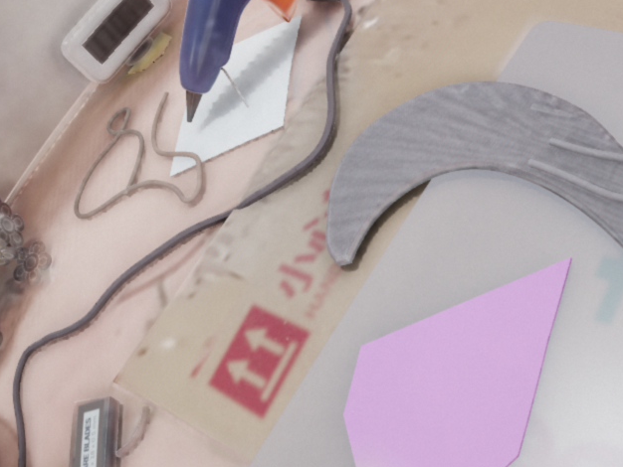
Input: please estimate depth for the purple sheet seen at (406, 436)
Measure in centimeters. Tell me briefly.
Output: 19.7cm from the camera.
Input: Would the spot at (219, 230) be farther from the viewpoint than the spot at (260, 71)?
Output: No
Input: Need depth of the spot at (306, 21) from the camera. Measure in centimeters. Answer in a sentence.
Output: It's 36.7cm away.
